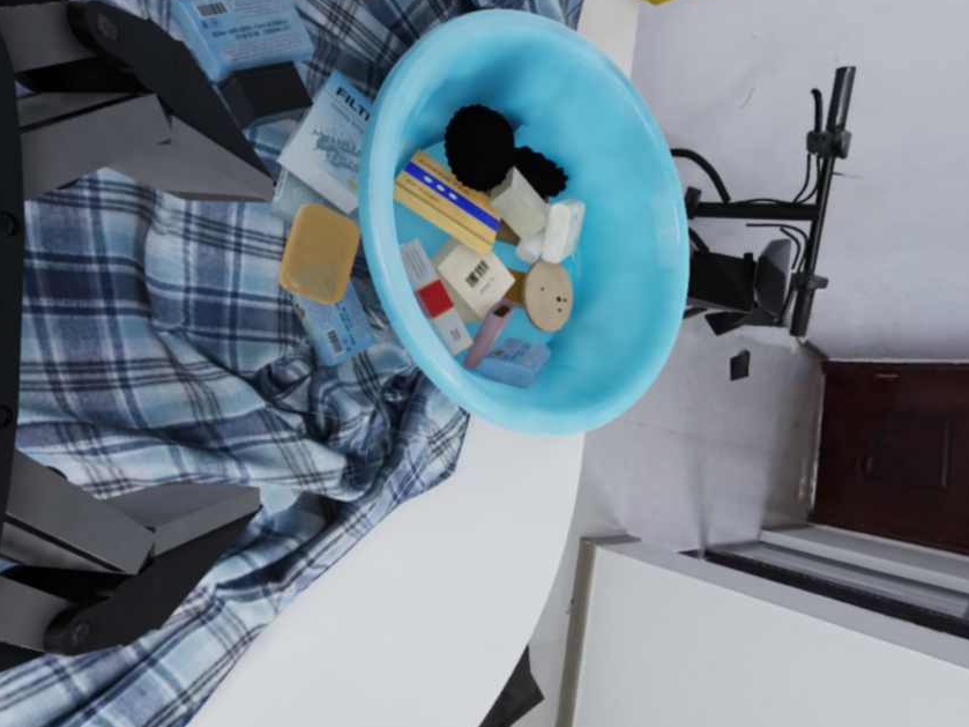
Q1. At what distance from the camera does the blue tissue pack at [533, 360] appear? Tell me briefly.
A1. Approximately 43.8 centimeters.

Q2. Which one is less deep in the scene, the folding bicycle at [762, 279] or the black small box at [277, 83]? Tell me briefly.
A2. The black small box is nearer.

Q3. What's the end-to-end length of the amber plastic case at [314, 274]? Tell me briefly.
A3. Best guess, 6.5 centimeters.

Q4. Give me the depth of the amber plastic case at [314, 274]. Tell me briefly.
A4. 35.1 centimeters.

